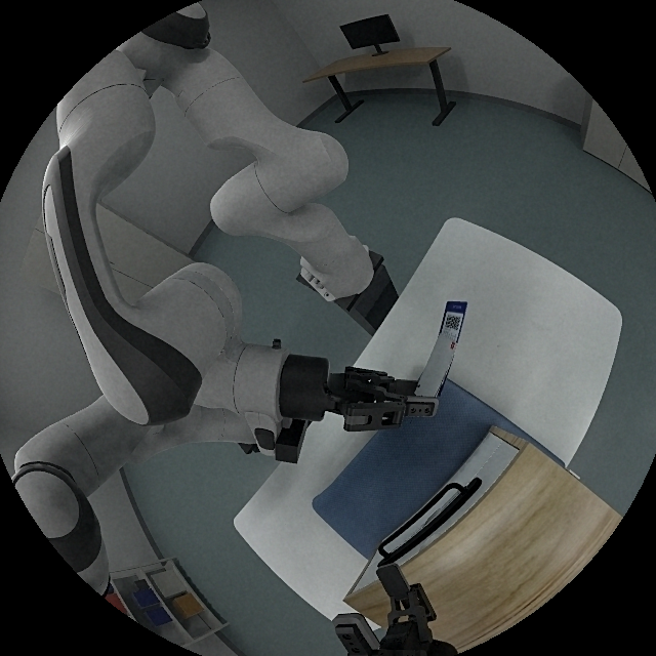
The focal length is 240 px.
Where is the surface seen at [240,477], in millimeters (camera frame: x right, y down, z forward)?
(-636, 1082, 1446)

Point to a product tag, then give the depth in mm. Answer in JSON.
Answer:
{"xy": [450, 335], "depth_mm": 252}

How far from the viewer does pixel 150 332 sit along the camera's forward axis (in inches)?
5.29

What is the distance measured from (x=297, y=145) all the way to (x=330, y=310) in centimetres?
125.4

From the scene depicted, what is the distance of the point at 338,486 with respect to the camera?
455mm

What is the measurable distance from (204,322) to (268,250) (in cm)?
194.7

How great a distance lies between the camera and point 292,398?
237 mm

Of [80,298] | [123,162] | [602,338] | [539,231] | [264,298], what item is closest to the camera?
[80,298]

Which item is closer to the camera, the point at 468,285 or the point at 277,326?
the point at 468,285

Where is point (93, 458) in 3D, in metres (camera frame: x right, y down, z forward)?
(-0.303, 0.169, 0.173)

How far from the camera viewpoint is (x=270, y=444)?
0.826 ft

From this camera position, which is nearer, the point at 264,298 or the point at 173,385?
the point at 173,385

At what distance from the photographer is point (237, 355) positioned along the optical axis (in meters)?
0.248

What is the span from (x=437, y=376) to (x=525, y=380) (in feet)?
1.066

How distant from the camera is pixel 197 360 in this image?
0.168 m

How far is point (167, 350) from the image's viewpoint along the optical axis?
0.456 feet

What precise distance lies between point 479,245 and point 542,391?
1.243 feet

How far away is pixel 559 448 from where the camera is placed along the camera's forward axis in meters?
0.296
